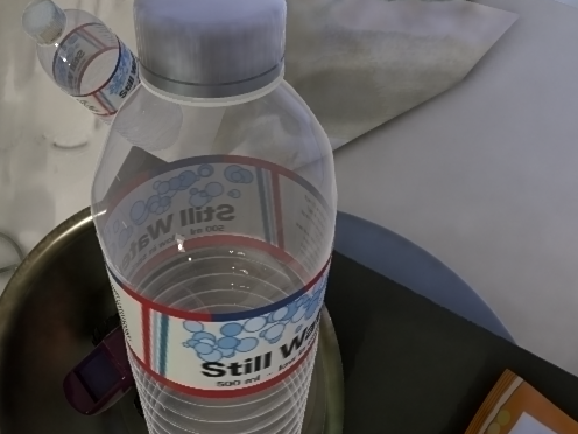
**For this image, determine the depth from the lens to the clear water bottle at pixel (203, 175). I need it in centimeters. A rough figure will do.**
Around 10 centimeters.

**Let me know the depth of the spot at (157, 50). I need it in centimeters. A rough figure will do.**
Around 10 centimeters.

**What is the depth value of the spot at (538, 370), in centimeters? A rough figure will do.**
Around 23 centimeters.

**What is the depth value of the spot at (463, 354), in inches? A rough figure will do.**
Around 9 inches.

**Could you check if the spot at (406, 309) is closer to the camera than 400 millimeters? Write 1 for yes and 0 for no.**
1

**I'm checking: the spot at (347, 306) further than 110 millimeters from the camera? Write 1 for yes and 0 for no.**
1

